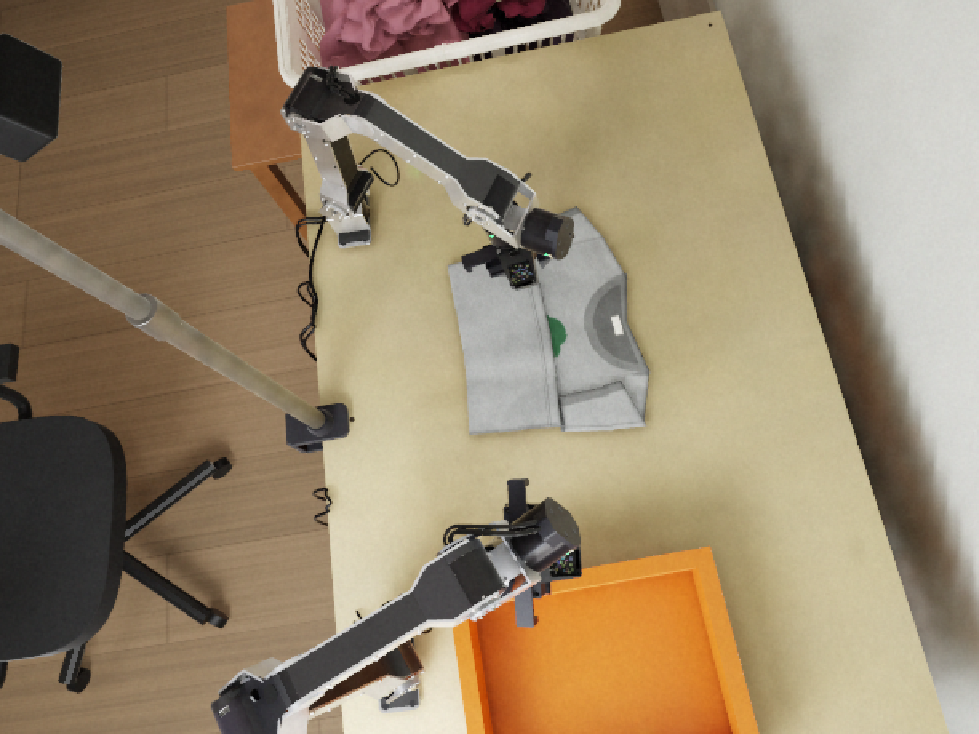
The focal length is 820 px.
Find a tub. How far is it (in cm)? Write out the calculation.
Location: (626, 648)
Opposite edges: (465, 719), (743, 676)
Span in the image = √((743 − 465)² + (719 − 676)²) = 281 px
Actual span ≈ 34.4 cm
Depth = focal length × actual span ÷ span in the image = 820 × 34.4 ÷ 281 = 100.4 cm
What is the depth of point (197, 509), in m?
2.121
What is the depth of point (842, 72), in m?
1.274
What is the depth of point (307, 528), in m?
2.063
